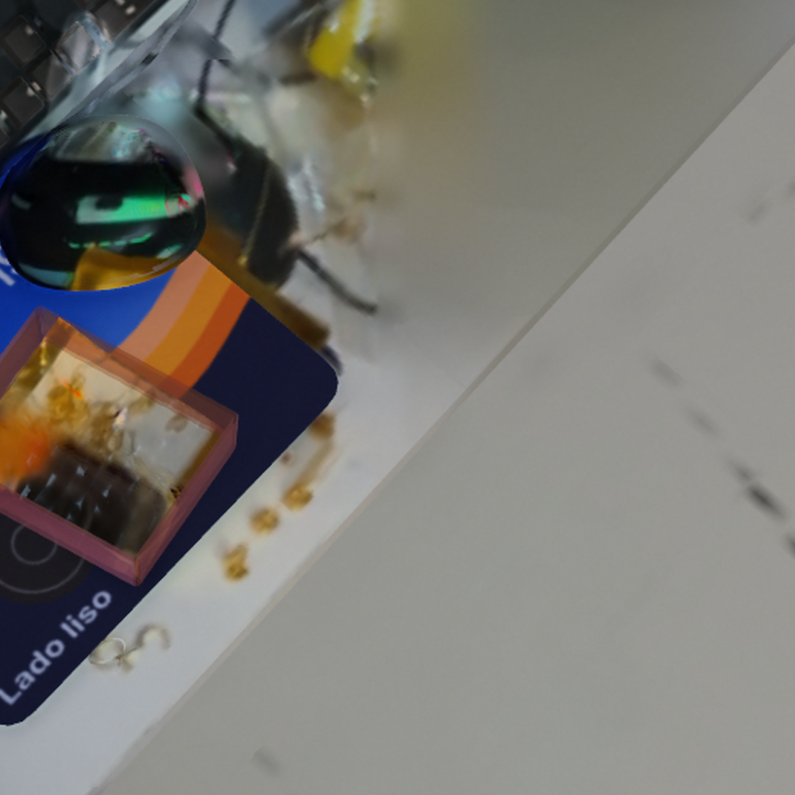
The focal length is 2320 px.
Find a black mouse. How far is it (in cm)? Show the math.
Position in the image: (77, 205)
Edge pixels: (4, 255), (192, 161)
Apparent span = sqrt((192 - 4)^2 + (255 - 161)^2) = 210 px
Real span: about 9.5 cm
Distance from the camera = focal length * real span / apparent span = 2320 * 9.5 / 210 = 105.0 cm
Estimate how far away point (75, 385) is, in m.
1.042
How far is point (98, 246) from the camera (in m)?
1.031
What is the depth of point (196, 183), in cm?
106.0
